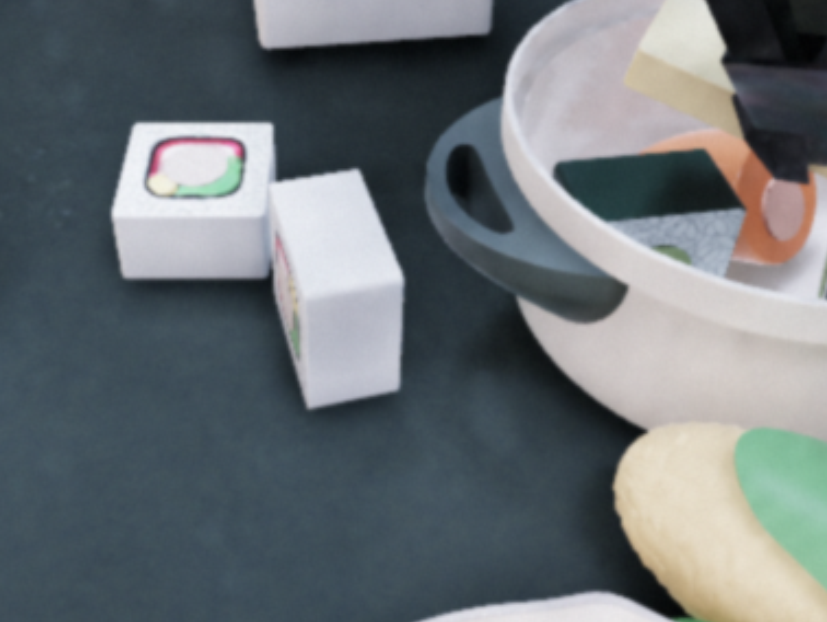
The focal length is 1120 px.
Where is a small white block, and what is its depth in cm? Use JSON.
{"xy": [324, 279], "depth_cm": 22.5}
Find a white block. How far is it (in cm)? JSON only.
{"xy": [213, 171], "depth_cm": 27.4}
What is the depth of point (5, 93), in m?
0.339
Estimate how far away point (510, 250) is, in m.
0.216
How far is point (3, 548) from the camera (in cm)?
21.9
